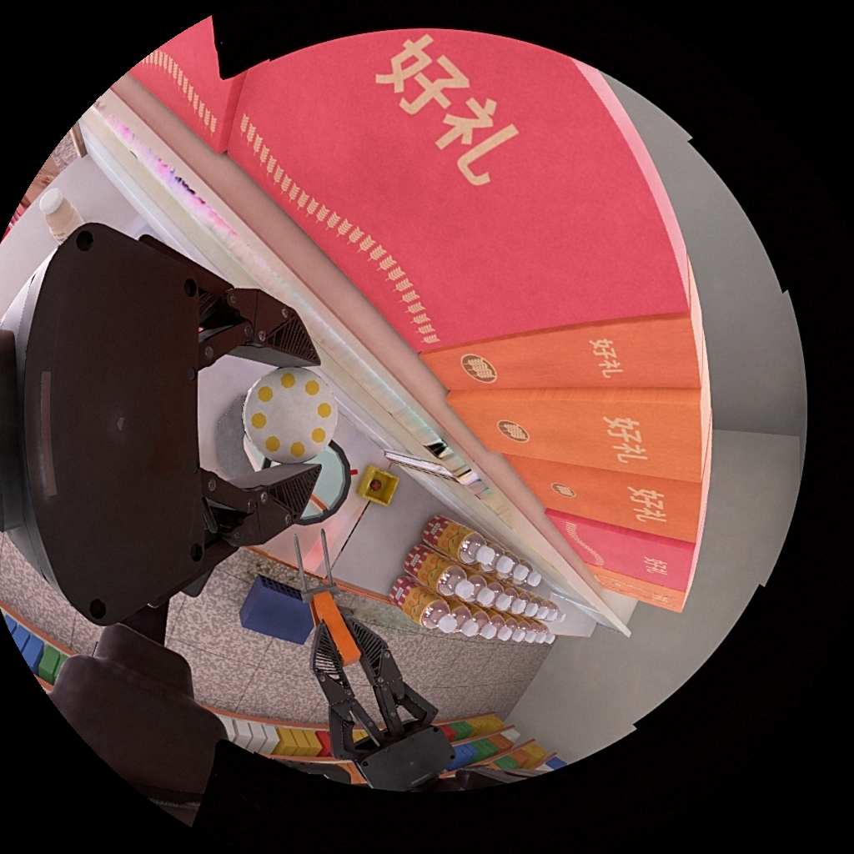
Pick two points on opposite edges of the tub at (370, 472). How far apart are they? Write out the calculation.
Actual size ≈ 6.8 cm
Opposite edges: (361, 478), (393, 492)
Size in pixels = √((393 − 361)² + (492 − 478)²) = 35 px
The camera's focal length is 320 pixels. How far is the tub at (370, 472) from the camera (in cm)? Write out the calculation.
Distance from the camera = focal length × actual size ÷ size in pixels = 320 × 6.8 ÷ 35 = 62.2 cm
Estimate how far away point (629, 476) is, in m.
0.359
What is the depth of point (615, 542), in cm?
54.3
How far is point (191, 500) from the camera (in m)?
0.065
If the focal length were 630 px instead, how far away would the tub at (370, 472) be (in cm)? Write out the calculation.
Distance from the camera = focal length × actual size ÷ size in pixels = 630 × 6.8 ÷ 35 = 122.4 cm
